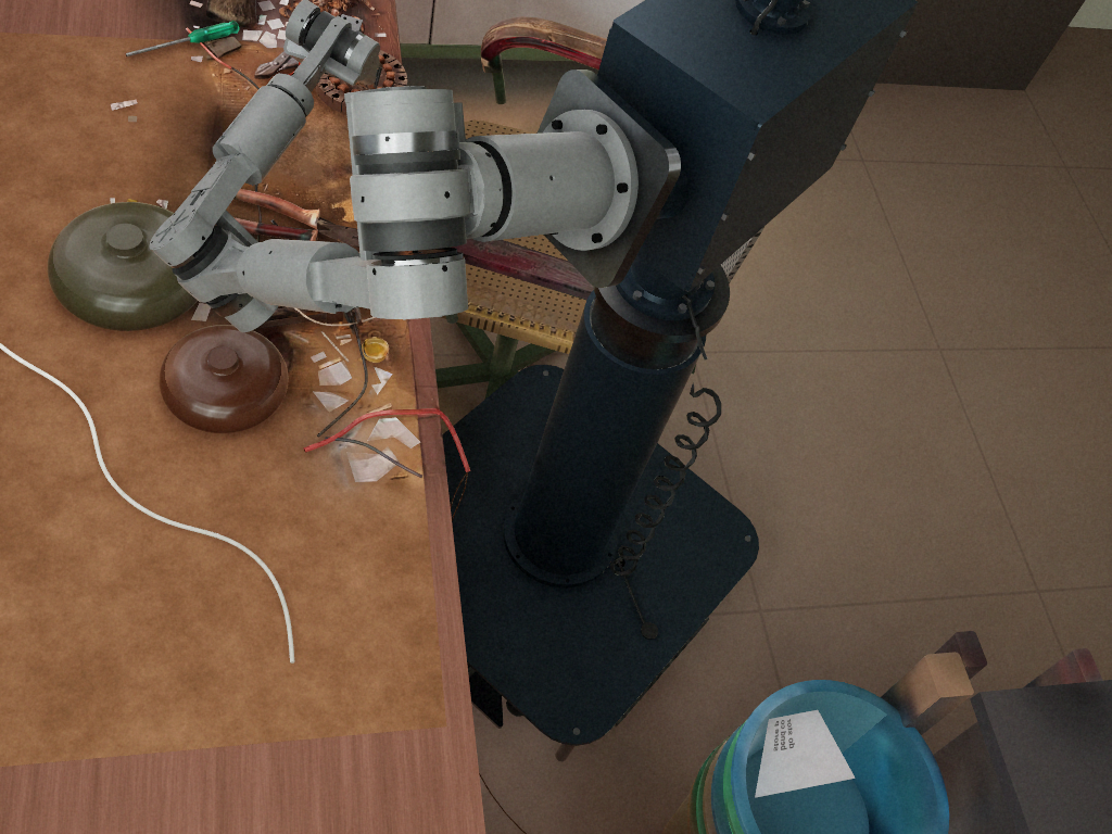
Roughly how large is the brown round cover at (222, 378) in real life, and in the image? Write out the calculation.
Physical span ≈ 13.9 cm
Opposite edges: (158, 378), (288, 378)
Apparent span = 288 - 158 = 130 px
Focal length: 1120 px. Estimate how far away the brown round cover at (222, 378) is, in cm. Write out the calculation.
Distance from the camera = focal length × physical span / apparent span = 1120 × 13.9 / 130 = 119.8 cm
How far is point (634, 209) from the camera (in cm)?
93.5
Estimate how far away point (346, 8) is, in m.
1.653
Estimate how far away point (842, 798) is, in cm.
156.3
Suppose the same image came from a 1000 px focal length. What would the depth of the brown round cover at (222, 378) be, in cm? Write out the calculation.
Distance from the camera = focal length × physical span / apparent span = 1000 × 13.9 / 130 = 106.9 cm
